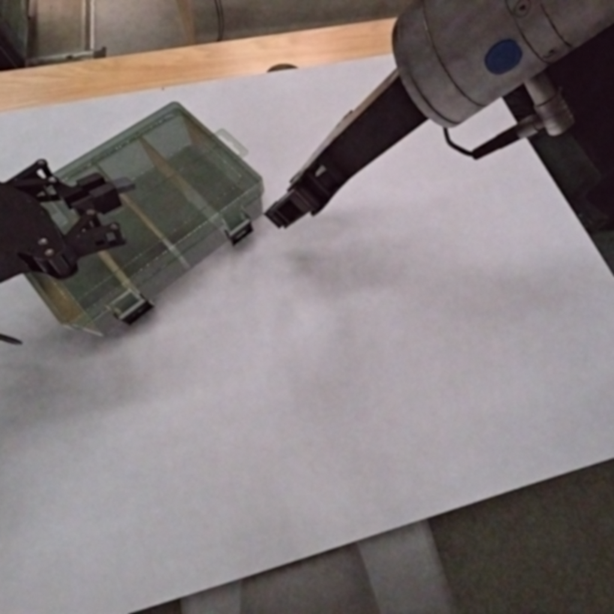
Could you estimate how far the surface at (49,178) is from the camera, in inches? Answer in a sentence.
Measured from the camera, the surface at (49,178) is 9.4 inches away.

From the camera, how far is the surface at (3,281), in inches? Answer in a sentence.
Looking through the camera, the surface at (3,281) is about 8.4 inches away.

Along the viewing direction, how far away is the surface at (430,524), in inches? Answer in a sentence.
From the look of it, the surface at (430,524) is 32.9 inches from the camera.

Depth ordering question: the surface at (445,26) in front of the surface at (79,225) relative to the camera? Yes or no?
Yes.

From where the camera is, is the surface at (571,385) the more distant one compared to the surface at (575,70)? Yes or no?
No.

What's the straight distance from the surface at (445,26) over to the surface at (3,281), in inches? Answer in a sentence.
A string stretched from the surface at (445,26) to the surface at (3,281) would measure 11.3 inches.

